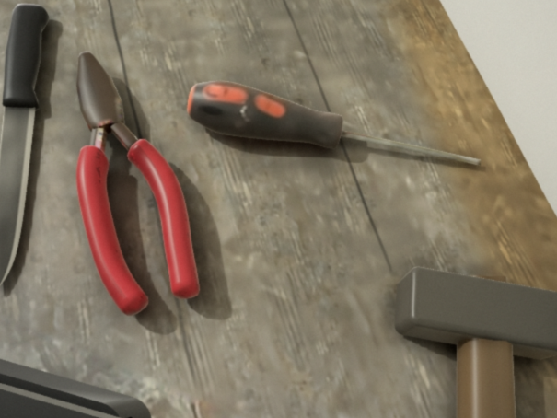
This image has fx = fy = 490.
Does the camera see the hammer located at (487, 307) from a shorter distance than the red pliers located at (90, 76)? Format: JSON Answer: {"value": true}
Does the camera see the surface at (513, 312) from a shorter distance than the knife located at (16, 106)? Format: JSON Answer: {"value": true}
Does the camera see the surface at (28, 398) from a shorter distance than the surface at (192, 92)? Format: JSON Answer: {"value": true}
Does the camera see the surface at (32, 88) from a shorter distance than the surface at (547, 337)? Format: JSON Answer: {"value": false}
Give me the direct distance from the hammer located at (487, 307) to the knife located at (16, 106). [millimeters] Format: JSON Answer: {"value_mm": 328}
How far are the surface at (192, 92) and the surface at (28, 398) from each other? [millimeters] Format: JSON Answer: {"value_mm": 272}
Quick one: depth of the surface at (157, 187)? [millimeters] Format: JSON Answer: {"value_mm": 303}
